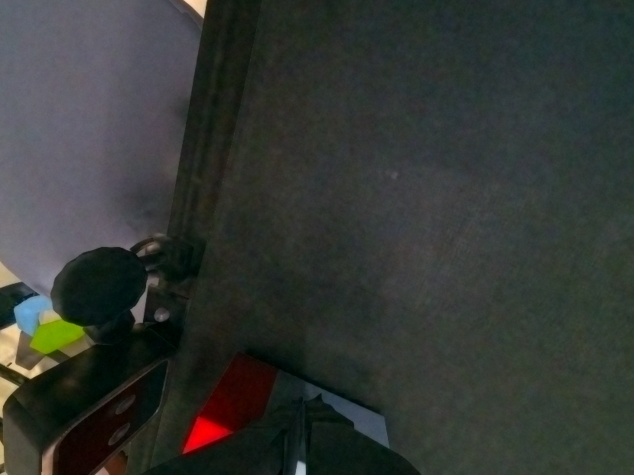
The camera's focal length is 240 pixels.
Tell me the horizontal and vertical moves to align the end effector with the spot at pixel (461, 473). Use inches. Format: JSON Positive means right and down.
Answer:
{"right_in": 3.1, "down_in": 2.0}
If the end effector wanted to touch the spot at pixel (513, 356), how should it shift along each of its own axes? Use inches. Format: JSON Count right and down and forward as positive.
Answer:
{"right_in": 3.6, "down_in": -0.7, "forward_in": 0.2}
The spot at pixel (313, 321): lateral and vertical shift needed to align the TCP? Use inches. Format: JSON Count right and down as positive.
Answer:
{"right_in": 0.1, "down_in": -1.2}
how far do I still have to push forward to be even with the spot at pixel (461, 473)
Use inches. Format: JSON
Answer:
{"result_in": 1.3}
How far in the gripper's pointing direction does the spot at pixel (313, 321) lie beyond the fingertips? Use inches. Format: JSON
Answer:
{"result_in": 0.5}
